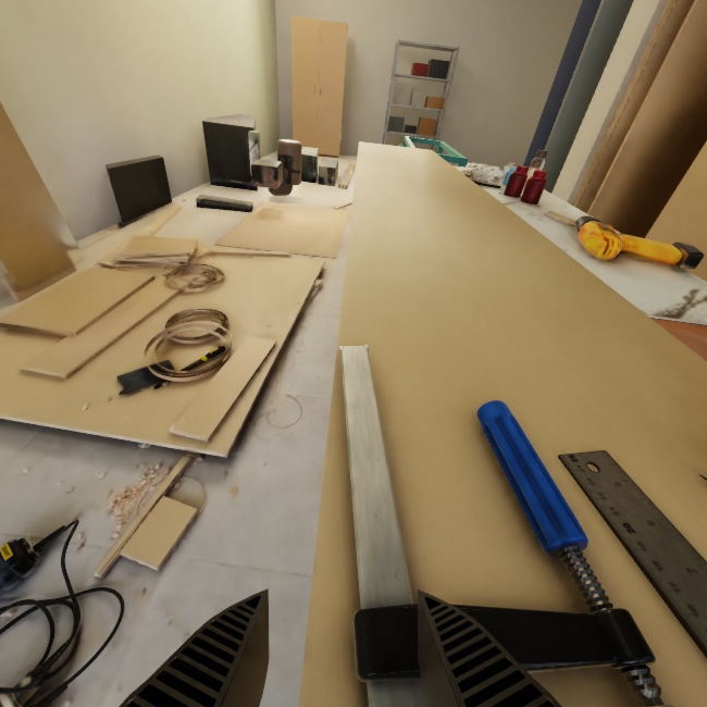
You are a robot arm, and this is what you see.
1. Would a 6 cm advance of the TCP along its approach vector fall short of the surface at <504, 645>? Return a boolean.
false
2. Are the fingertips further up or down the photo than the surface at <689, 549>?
down
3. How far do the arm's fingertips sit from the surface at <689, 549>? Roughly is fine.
about 22 cm
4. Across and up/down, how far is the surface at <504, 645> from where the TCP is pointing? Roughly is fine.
right: 7 cm, down: 3 cm
